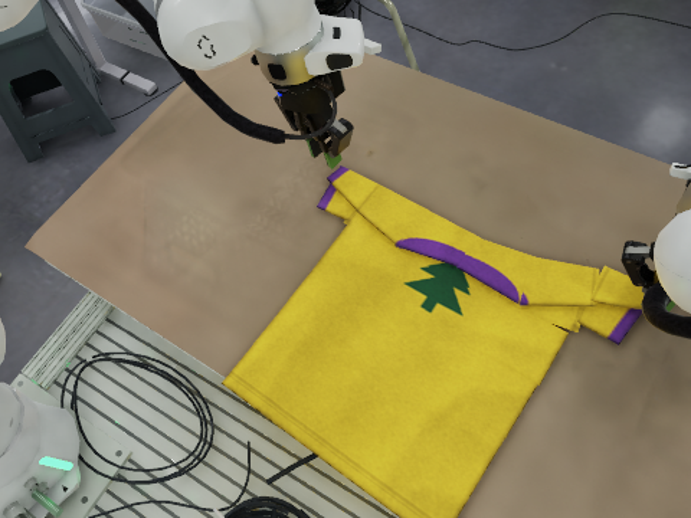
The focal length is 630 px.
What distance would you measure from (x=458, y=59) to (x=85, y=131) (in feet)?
4.58

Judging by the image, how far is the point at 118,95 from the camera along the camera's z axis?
93.21 inches

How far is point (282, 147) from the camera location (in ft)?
3.32

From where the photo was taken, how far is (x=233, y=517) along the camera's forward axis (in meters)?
0.85

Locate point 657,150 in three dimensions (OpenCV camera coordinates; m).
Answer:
(0.984, -0.344, 2.075)

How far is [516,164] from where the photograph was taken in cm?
96.7

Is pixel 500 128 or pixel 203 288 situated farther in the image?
pixel 500 128

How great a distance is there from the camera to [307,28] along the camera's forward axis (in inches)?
28.07

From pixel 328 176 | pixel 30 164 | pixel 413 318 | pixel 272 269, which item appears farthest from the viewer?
pixel 30 164

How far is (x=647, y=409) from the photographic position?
77.5cm

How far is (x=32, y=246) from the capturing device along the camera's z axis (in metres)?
0.95

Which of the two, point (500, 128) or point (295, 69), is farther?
point (500, 128)

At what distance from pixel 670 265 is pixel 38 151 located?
2.20m

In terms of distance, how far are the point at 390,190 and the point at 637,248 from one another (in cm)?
34.3

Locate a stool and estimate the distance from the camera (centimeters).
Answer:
(39, 68), 198.2 centimeters

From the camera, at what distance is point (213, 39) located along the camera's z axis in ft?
2.19

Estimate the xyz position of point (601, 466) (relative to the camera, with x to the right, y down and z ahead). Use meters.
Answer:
(0.291, 0.238, 0.745)

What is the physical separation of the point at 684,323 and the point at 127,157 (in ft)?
2.71
